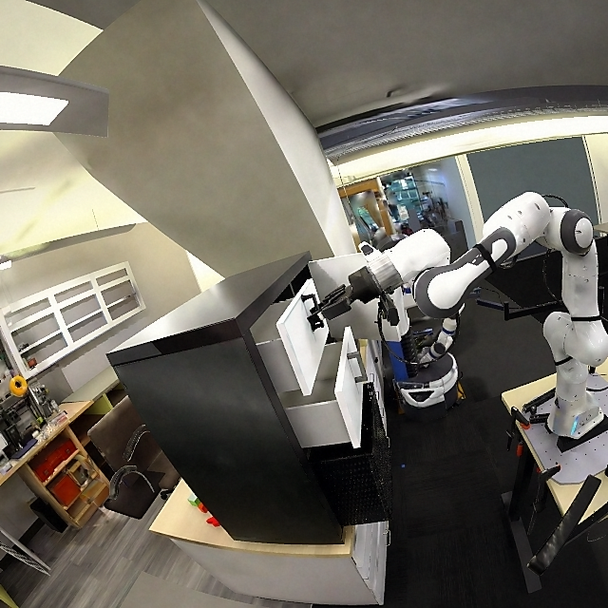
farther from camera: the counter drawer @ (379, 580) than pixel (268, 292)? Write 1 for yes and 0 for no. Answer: 1
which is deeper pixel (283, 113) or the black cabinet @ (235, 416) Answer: Pixel (283, 113).
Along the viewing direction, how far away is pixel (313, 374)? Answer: About 650 millimetres.
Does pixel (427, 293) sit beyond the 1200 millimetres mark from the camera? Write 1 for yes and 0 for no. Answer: 0
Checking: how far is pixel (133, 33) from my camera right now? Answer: About 706 millimetres.
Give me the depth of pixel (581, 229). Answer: About 459 millimetres.
